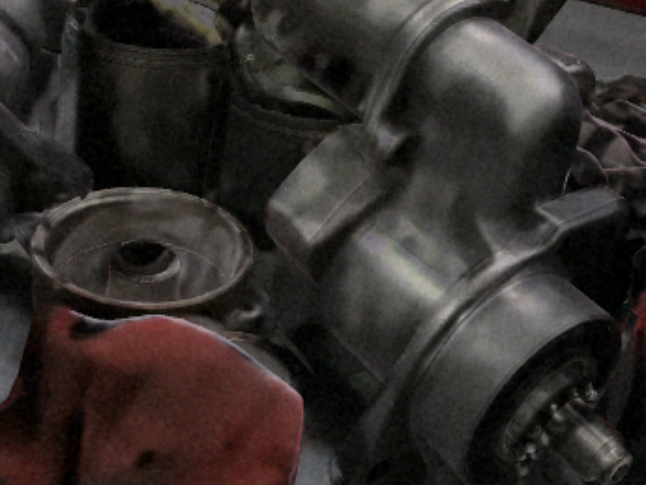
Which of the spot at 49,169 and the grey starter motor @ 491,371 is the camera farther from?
spot at 49,169

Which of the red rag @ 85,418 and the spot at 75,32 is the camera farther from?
spot at 75,32

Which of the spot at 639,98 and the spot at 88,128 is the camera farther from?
spot at 639,98

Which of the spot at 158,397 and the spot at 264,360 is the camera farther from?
spot at 264,360

